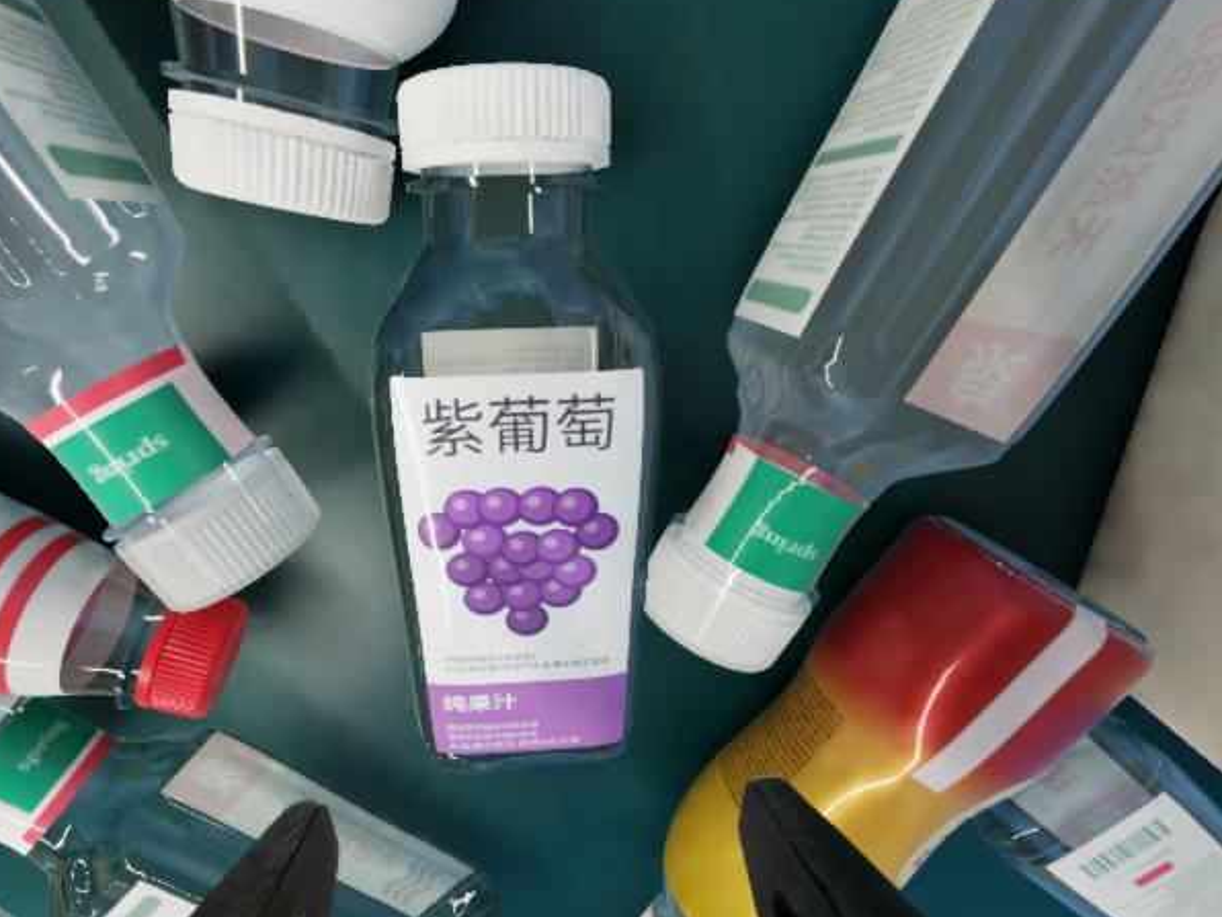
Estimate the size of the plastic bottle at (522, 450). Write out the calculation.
Physical size ≈ 12.6 cm
Edges: (491, 162), (556, 763)
Size in the image = √((556 - 491)² + (763 - 162)²) = 605 px
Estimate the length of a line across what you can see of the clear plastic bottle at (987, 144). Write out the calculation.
Physical size ≈ 6.6 cm
Edges: (859, 76), (1174, 243)
Size in the image = √((1174 - 859)² + (243 - 76)²) = 357 px
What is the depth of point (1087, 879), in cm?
18.7
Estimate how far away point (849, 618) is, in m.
0.179
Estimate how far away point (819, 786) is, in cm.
17.5
